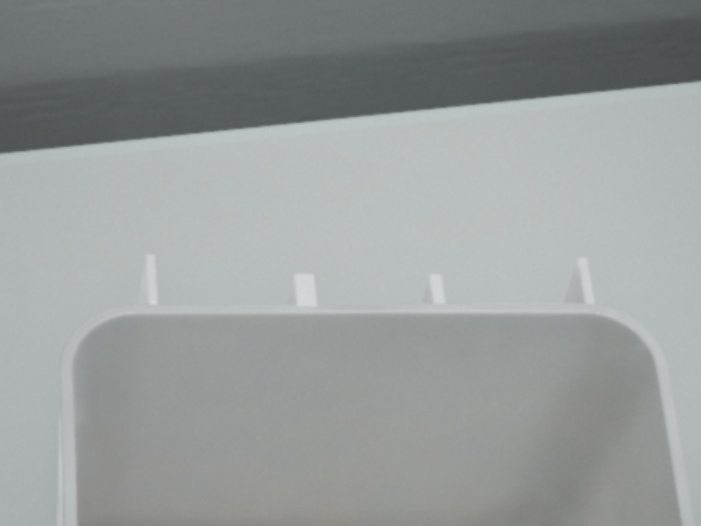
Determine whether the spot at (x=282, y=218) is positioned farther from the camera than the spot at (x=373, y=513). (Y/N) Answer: Y
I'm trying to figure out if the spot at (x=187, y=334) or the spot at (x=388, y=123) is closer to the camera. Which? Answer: the spot at (x=187, y=334)
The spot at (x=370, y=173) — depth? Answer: around 58.2 centimetres
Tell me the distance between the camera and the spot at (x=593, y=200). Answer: around 58.6 centimetres
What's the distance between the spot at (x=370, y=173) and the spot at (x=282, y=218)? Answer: around 2.2 centimetres
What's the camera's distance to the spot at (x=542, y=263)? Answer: around 57.4 centimetres
